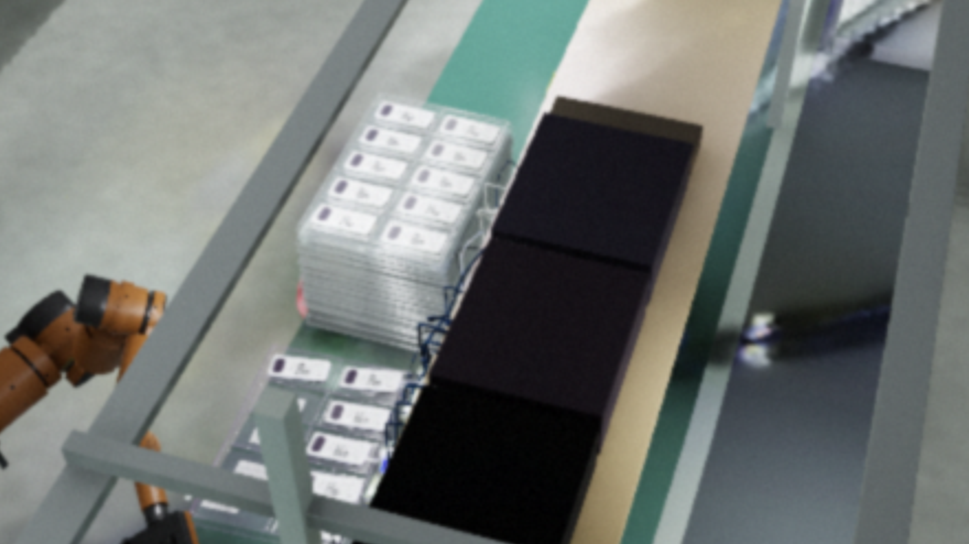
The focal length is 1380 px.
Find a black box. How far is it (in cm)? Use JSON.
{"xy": [589, 166], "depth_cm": 288.7}
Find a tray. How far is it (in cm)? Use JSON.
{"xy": [388, 214], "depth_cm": 313.1}
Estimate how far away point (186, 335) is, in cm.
234.8
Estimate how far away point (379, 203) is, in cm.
315.6
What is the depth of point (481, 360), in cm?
252.8
